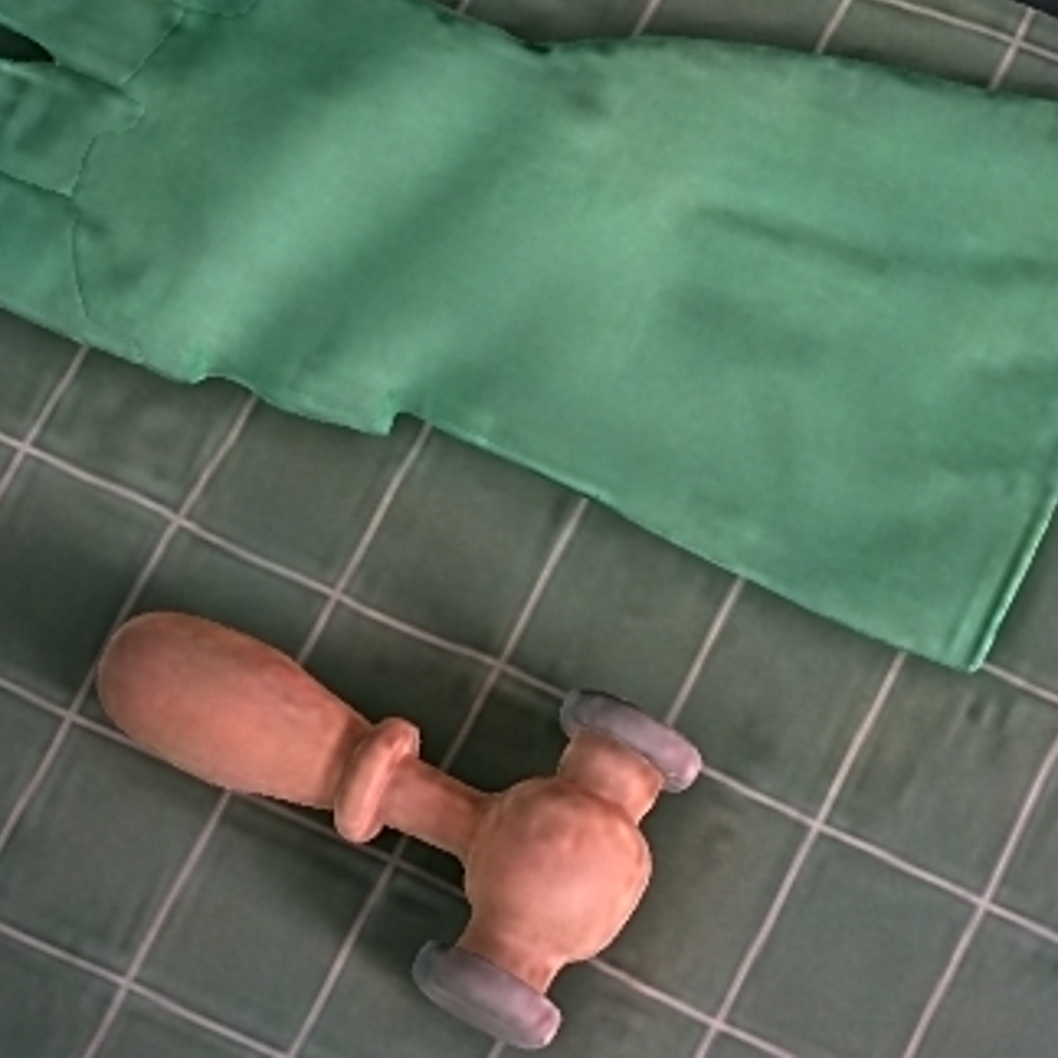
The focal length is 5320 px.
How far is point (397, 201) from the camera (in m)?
1.180
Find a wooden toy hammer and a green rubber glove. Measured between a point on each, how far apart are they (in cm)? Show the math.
Wooden toy hammer: at (525, 886), depth ≈ 109.6 cm
Green rubber glove: at (705, 361), depth ≈ 116.6 cm
Gap across the image ≈ 11.3 cm
Depth gap = 116.6 − 109.6 = 7.0 cm
Distance = √(gap across the image² + depth gap²) = √(11.3² + 7.0²) = 13.3 cm
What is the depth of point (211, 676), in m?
1.119
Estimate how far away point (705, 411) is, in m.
1.163
